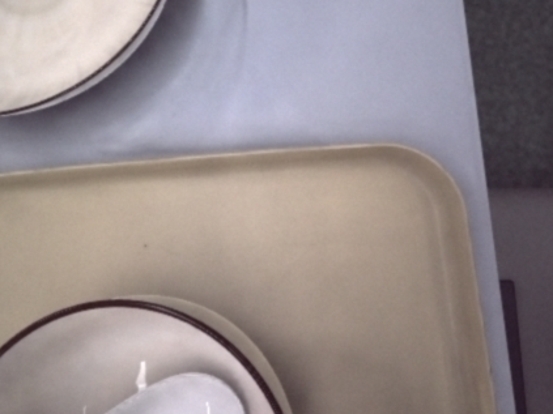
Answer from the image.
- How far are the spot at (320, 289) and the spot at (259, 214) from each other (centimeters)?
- 5 centimeters
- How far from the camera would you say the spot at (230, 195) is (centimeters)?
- 19 centimeters
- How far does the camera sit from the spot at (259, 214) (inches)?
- 8 inches
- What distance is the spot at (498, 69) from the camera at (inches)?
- 32 inches
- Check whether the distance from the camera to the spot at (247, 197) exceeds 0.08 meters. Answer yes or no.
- yes
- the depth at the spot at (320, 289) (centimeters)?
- 19 centimeters
